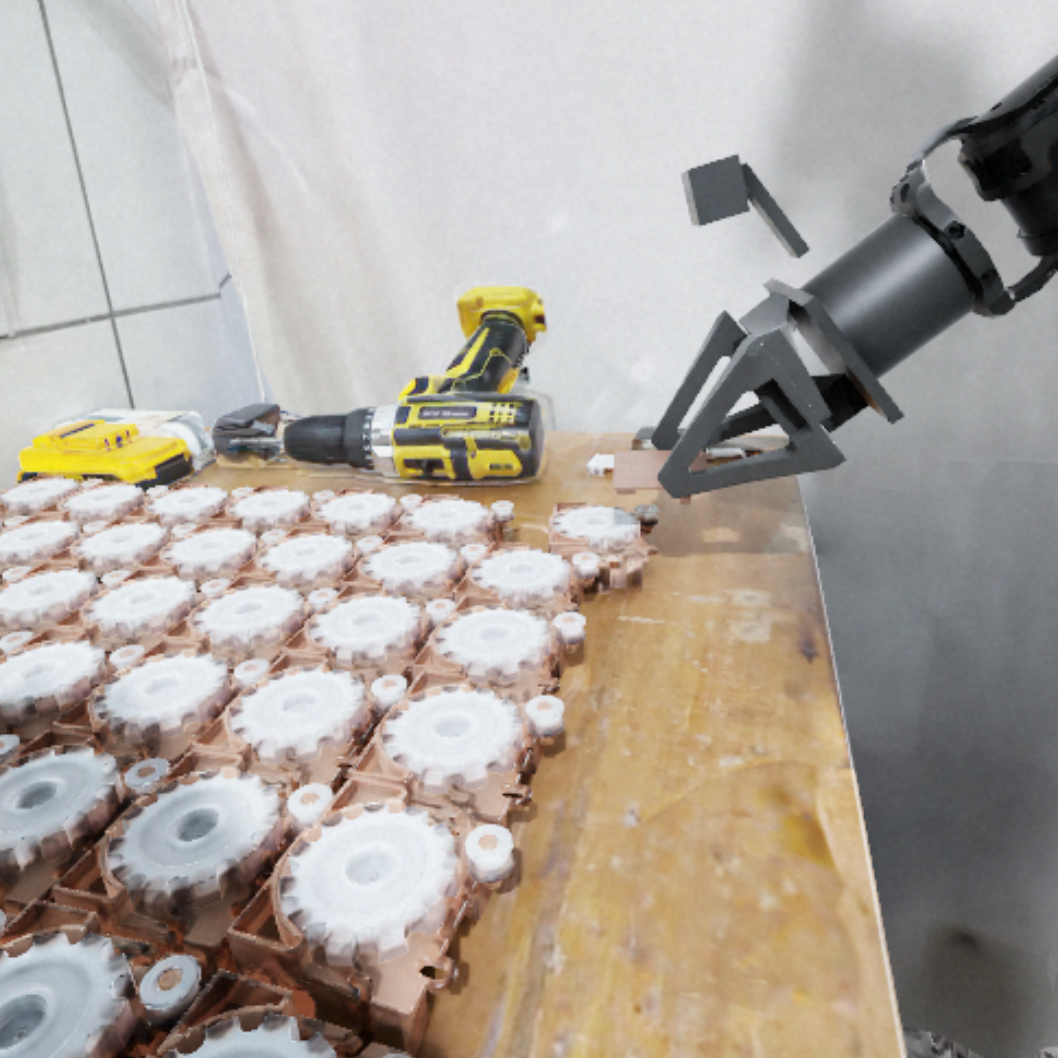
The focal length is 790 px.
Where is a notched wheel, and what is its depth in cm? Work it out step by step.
Pixel: (333, 906)
Opposite edges: (299, 931), (450, 831)
Span in pixels = √((450 − 299)² + (931 − 831)²) = 181 px
Actual span ≈ 4.5 cm
Distance = focal length × actual span ÷ span in pixels = 790 × 4.5 ÷ 181 = 19.6 cm
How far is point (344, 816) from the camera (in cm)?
23.2
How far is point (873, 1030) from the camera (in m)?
0.19
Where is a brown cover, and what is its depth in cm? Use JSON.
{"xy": [635, 462], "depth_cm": 41.7}
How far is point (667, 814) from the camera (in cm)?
26.2
